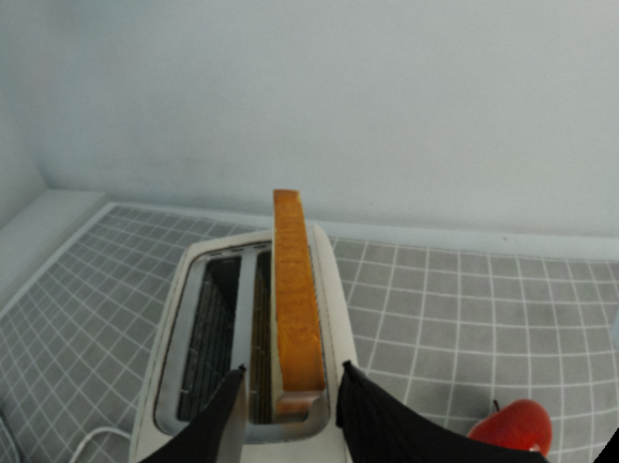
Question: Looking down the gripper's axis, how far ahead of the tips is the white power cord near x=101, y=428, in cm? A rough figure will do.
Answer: Approximately 12 cm.

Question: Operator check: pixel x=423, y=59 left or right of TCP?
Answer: Pretty sure it's right.

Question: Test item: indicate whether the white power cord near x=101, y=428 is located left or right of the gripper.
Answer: I'm going with left.

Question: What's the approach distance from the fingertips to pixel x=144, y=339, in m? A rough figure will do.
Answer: Estimated 0.25 m.

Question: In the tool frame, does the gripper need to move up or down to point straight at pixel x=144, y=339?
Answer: Move the gripper down.

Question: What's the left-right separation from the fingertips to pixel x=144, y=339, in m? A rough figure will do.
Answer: 0.19 m left or so.

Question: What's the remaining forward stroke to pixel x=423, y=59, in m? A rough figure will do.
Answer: 0.21 m from the fingertips.

